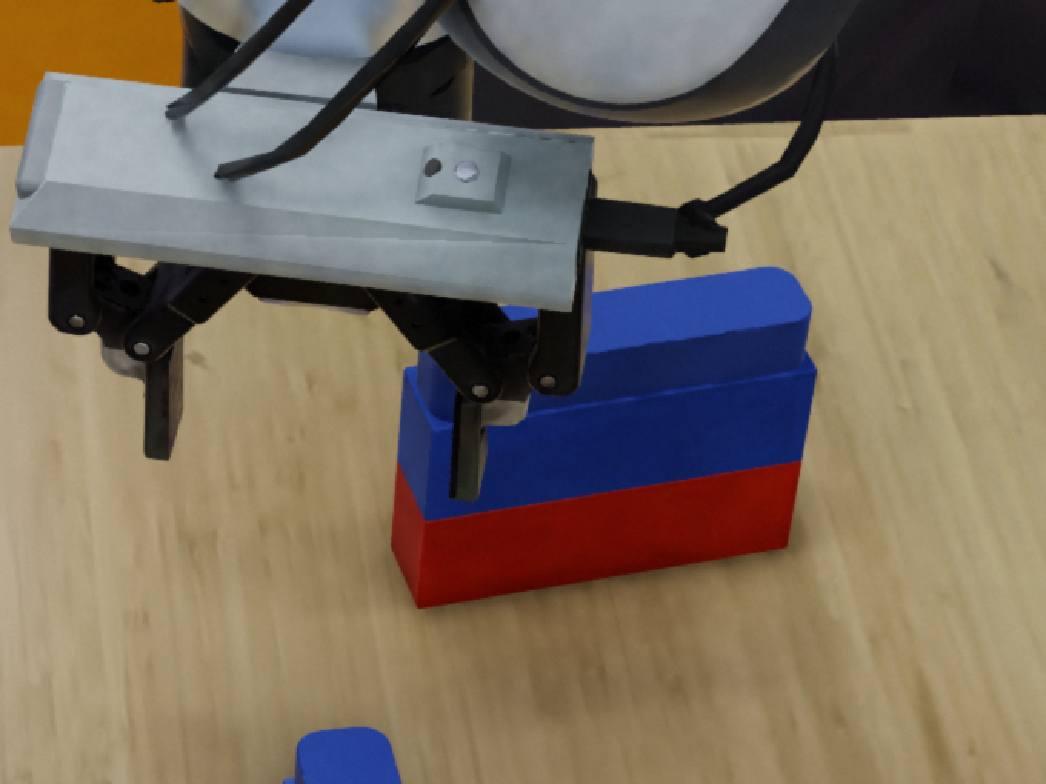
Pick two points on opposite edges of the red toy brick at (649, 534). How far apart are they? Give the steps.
Physical size ≈ 13.1 cm
Edges: (390, 534), (789, 534)
Size in the image = 789 - 390 = 399 px
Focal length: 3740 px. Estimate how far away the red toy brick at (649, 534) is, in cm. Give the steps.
Distance = focal length × physical size / size in the image = 3740 × 13.1 / 399 = 122.8 cm
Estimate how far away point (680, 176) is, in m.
1.37
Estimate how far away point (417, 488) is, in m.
1.17
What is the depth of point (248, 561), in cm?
120.6
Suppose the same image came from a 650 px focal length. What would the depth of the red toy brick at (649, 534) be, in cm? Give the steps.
Distance = focal length × physical size / size in the image = 650 × 13.1 / 399 = 21.3 cm
